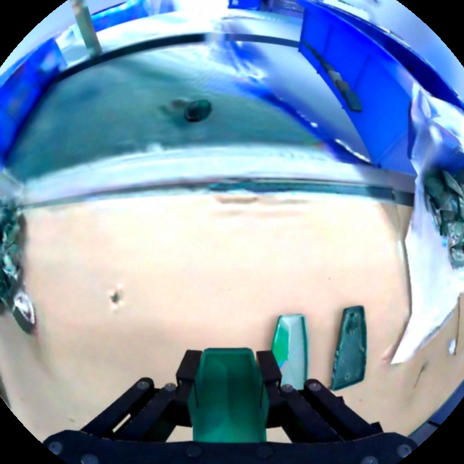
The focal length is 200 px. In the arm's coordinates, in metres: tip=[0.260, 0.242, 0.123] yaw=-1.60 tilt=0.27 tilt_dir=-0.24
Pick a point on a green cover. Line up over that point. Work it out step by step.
Green cover: pixel (346, 362)
Where the gripper would land: (225, 336)
Error right in the picture ≈ 0.110 m
Error up in the picture ≈ -0.039 m
Picture right, in the arm's axes = (cos(yaw), sin(yaw)) = (cos(-1.60), sin(-1.60)) = (-0.029, -1.000)
Picture up, in the arm's axes = (-sin(yaw), cos(yaw)) = (1.000, -0.029)
Move = error right · picture right + error up · picture up = 0.110 · (-0.029, -1.000) + (-0.039) · (1.000, -0.029) = (-0.042, -0.109) m
Goal = tip + move = (0.260, 0.242) + (-0.042, -0.109) = (0.218, 0.133) m
Distance to move = √((-0.042)² + (-0.109)²) = 0.117 m
Already lined up (within 0.02 m)? 0.117 ≥ 0.02, so no
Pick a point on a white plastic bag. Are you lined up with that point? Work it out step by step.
White plastic bag: pixel (428, 302)
Where the gripper would land: (225, 336)
Error right in the picture ≈ 0.248 m
Error up in the picture ≈ -0.004 m
Picture right, in the arm's axes = (cos(yaw), sin(yaw)) = (cos(-1.60), sin(-1.60)) = (-0.029, -1.000)
Picture up, in the arm's axes = (-sin(yaw), cos(yaw)) = (1.000, -0.029)
Move = error right · picture right + error up · picture up = 0.248 · (-0.029, -1.000) + (-0.004) · (1.000, -0.029) = (-0.011, -0.248) m
Goal = tip + move = (0.260, 0.242) + (-0.011, -0.248) = (0.249, -0.006) m
Distance to move = √((-0.011)² + (-0.248)²) = 0.248 m
Lined up (within 0.02 m)? 0.248 ≥ 0.02, so no
